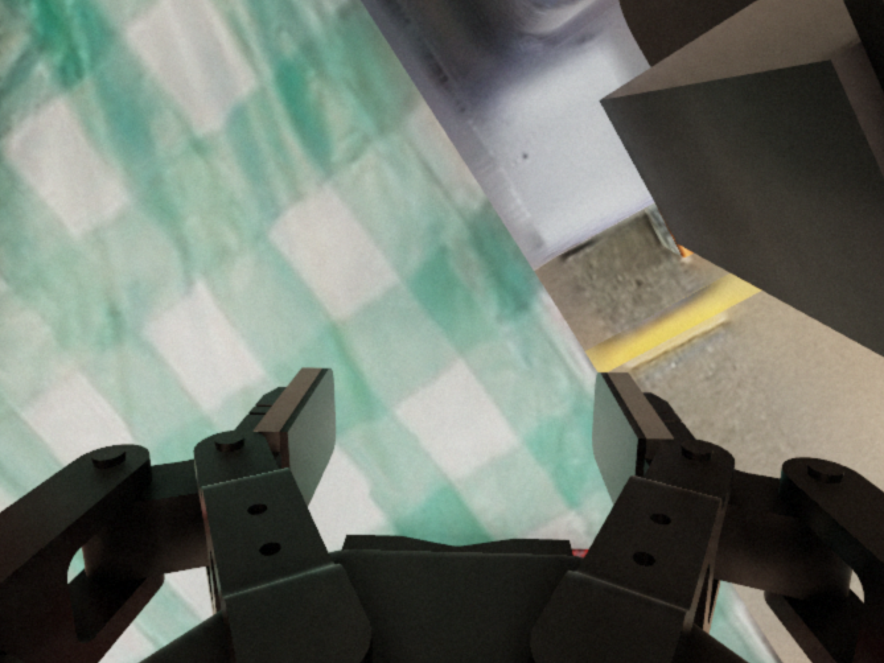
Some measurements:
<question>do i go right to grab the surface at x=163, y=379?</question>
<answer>no</answer>
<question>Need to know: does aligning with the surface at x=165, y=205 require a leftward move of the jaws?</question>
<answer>yes</answer>
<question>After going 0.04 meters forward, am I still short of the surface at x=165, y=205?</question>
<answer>yes</answer>
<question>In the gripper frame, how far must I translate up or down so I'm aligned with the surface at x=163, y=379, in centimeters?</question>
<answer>1.9 centimeters down.</answer>
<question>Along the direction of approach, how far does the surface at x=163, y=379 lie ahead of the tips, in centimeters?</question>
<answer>About 6.2 centimeters.</answer>
